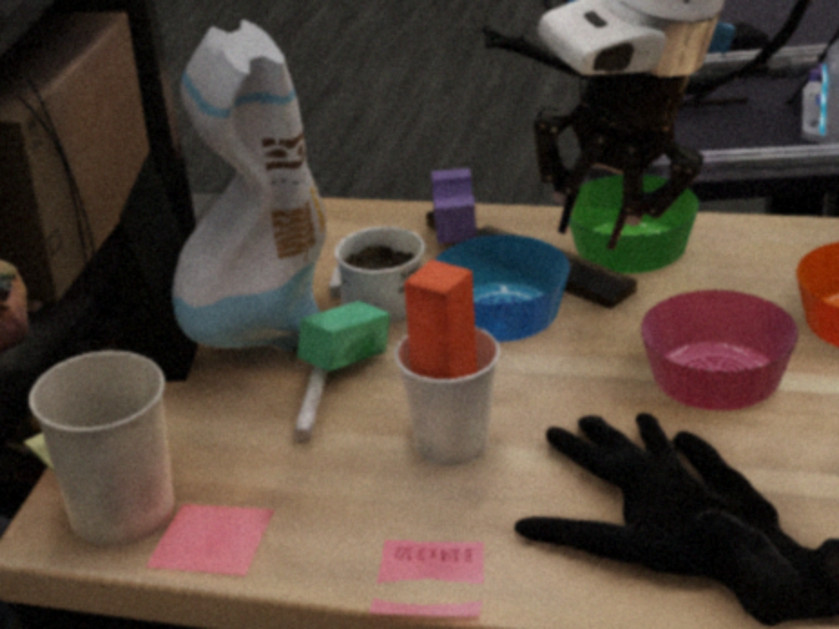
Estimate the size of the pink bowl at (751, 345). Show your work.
Real size ≈ 10.9 cm
Edges: (647, 350), (793, 350)
Apparent size = 793 - 647 = 146 px
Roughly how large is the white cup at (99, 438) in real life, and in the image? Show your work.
Real size ≈ 14.7 cm
Edges: (93, 352), (108, 545)
Apparent size = sqrt((108 - 93)^2 + (545 - 352)^2) = 194 px
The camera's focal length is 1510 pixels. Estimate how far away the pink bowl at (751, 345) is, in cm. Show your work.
Distance = focal length * real size / apparent size = 1510 * 10.9 / 146 = 112.7 cm
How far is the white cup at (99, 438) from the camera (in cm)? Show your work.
Distance = focal length * real size / apparent size = 1510 * 14.7 / 194 = 114.4 cm
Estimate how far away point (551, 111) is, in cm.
123.9
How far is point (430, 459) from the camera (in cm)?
118.1
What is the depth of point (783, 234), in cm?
140.3
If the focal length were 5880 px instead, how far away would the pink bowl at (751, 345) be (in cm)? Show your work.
Distance = focal length * real size / apparent size = 5880 * 10.9 / 146 = 439.0 cm
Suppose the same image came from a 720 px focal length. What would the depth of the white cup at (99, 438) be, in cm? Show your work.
Distance = focal length * real size / apparent size = 720 * 14.7 / 194 = 54.6 cm
